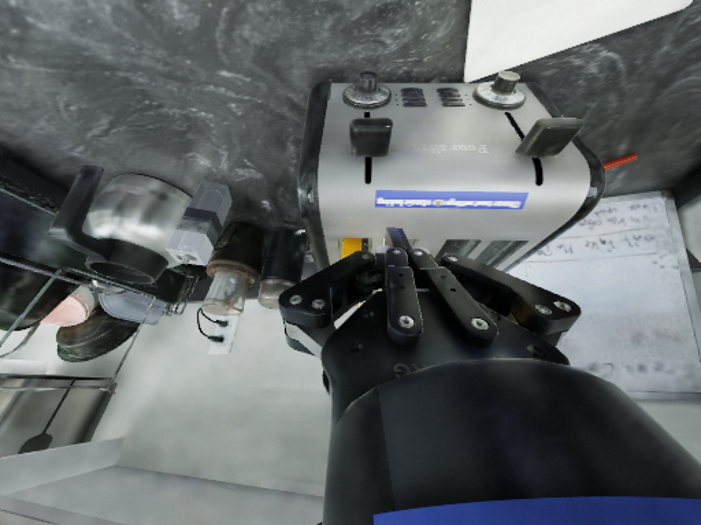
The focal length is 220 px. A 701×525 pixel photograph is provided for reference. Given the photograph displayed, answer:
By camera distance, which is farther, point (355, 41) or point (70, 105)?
point (70, 105)

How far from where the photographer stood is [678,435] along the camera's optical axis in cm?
34.1

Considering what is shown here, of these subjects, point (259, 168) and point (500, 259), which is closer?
point (500, 259)

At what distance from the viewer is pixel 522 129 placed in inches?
7.95

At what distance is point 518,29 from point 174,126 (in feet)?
1.43

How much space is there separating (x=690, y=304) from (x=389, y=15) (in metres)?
0.64

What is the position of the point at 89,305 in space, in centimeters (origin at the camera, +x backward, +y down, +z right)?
(-51.6, 10.4, -62.6)

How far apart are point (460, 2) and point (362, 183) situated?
208mm

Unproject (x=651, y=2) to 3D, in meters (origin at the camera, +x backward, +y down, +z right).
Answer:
(-0.193, -0.234, 0.270)

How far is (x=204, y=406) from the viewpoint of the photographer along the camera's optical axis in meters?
0.54

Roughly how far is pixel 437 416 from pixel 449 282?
0.07 metres

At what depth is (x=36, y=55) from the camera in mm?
248

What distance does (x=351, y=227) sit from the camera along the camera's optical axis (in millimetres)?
210

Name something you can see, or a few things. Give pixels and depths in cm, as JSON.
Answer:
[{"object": "dish rack", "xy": [25, 216], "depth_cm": 36.0}, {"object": "dark brown cylinder", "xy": [247, 260], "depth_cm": 44.9}, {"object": "grey rectangular container", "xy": [193, 227], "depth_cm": 34.9}, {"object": "steel coffee pot", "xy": [99, 227], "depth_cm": 34.0}]

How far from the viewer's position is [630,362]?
14.66 inches

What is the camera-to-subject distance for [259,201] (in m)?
0.44

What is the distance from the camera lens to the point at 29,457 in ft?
1.35

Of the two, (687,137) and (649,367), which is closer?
(687,137)
